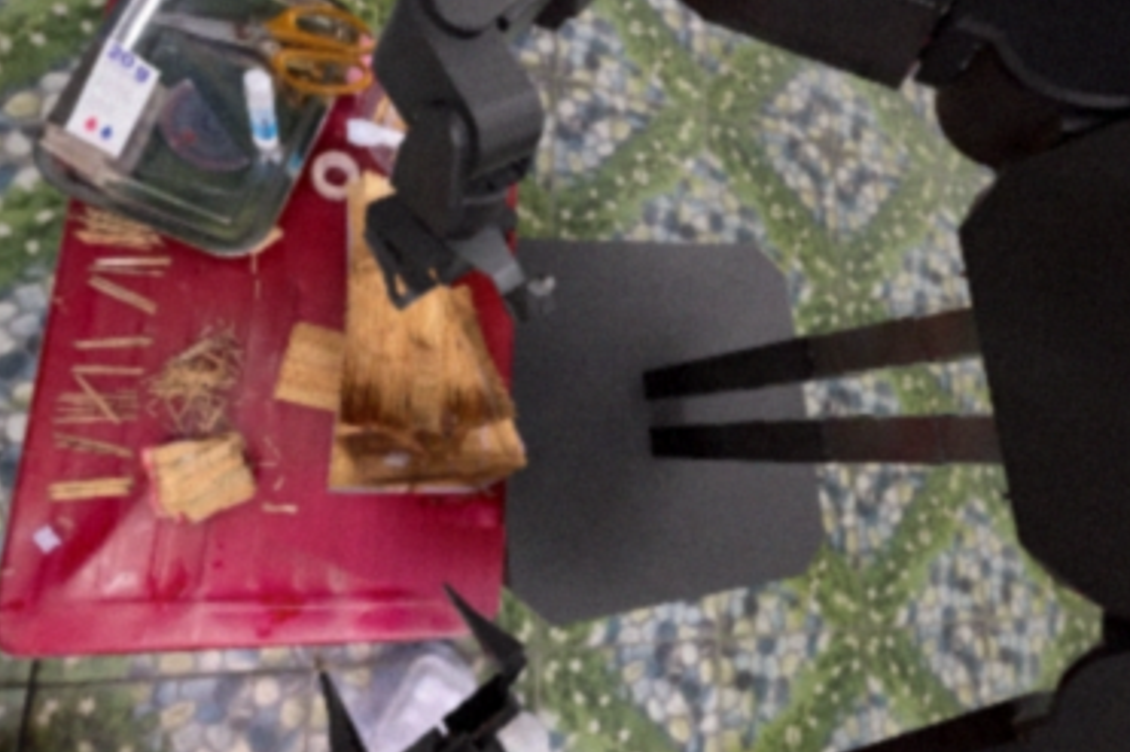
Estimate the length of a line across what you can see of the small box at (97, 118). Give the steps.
True span: about 11.5 cm
Edge pixels: (67, 161), (139, 59)
Span in the image = sqrt((139 - 67)^2 + (161 - 59)^2) = 125 px
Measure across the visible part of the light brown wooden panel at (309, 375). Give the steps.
True span: about 8.0 cm
Edge pixels: (303, 404), (320, 325)
Span in the image = sqrt((320 - 303)^2 + (404 - 325)^2) = 81 px
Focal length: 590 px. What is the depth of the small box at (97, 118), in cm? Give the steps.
Depth = focal length * true span / span in the image = 590 * 11.5 / 125 = 54.3 cm
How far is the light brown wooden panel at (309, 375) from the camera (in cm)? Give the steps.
Depth = focal length * true span / span in the image = 590 * 8.0 / 81 = 58.3 cm
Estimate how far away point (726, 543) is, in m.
0.989
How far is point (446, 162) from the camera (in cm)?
34.5
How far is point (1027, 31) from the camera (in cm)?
33.2
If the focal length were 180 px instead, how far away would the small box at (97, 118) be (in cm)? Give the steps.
Depth = focal length * true span / span in the image = 180 * 11.5 / 125 = 16.6 cm
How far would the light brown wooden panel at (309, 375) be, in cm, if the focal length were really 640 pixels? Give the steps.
Depth = focal length * true span / span in the image = 640 * 8.0 / 81 = 63.2 cm
